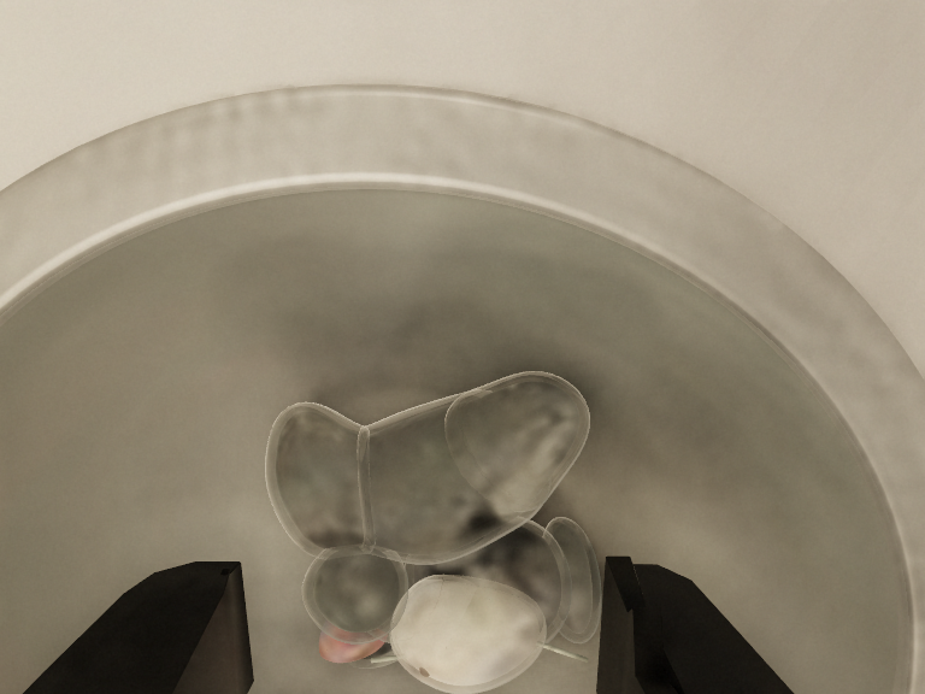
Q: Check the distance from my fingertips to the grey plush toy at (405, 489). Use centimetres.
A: That's about 2.2 cm.
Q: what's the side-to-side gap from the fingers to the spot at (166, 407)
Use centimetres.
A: Just about 5.0 cm to the left.
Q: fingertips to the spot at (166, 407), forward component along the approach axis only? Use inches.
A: 1.2 in ahead.
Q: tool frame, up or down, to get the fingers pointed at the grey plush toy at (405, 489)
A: Shift up.
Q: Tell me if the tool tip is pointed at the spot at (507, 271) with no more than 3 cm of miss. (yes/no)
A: no
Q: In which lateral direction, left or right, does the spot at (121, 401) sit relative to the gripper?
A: From what I can see, left.
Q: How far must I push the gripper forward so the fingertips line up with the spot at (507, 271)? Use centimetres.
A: About 2.2 cm.
